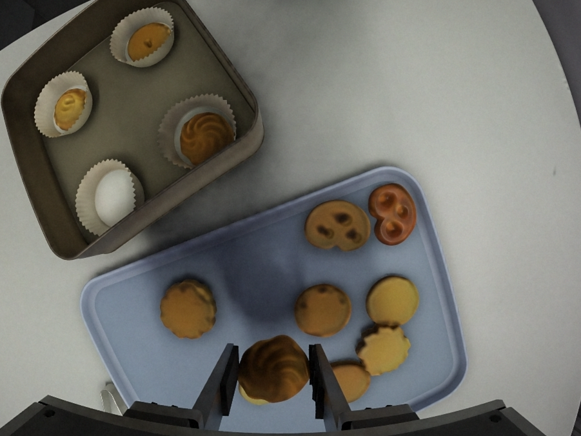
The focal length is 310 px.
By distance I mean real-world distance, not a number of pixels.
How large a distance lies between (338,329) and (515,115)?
0.878 feet

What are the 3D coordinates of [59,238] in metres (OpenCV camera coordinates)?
(-0.180, 0.017, 0.196)

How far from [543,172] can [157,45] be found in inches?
15.44

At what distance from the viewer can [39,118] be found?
209mm

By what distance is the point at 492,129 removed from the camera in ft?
0.804

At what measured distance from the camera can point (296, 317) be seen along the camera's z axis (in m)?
0.230

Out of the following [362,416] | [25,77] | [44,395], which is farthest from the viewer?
[44,395]

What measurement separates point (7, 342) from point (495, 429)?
0.427 m

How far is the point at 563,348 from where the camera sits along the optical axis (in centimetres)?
25.4

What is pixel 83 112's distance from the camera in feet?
0.684

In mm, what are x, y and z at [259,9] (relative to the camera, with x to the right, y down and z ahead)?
(-26, -187, 236)

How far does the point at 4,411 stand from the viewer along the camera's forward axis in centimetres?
23.1

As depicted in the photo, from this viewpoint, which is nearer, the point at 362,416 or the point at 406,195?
the point at 362,416

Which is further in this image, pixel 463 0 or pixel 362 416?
pixel 463 0

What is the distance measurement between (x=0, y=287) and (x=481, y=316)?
19.54 inches

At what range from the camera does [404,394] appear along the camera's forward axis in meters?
0.240

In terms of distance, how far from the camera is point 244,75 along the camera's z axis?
0.777 feet

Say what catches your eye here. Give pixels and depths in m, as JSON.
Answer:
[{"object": "reddish-brown pretzel cookie", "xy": [395, 231], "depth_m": 0.231}, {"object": "brown swirl cookie", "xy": [280, 358], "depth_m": 0.163}, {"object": "brown spotted round cookie", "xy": [315, 311], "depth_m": 0.228}, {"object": "white paper cup", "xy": [120, 49], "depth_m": 0.220}, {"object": "light brown pretzel cookie", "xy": [331, 226], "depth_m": 0.226}, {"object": "scalloped round cookie", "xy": [198, 311], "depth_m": 0.220}]
